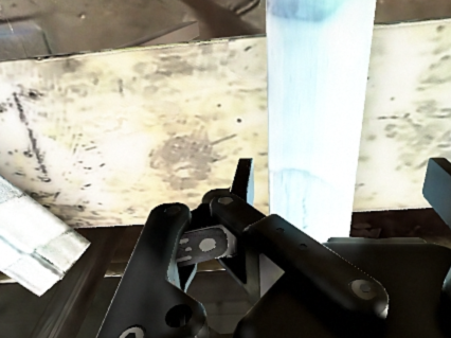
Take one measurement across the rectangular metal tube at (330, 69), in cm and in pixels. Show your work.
Physical size ≈ 7.5 cm
Endpoints: (267, 69), (368, 69)
Apparent size = 368 − 267 = 101 px
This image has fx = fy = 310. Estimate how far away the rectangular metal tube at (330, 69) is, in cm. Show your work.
Distance from the camera = focal length × physical size ÷ apparent size = 310 × 7.5 ÷ 101 = 23.0 cm
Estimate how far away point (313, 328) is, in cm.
6.8
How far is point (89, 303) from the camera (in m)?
0.705
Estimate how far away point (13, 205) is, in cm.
32.5
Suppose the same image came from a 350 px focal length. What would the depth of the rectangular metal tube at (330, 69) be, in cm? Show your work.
Distance from the camera = focal length × physical size ÷ apparent size = 350 × 7.5 ÷ 101 = 26.0 cm
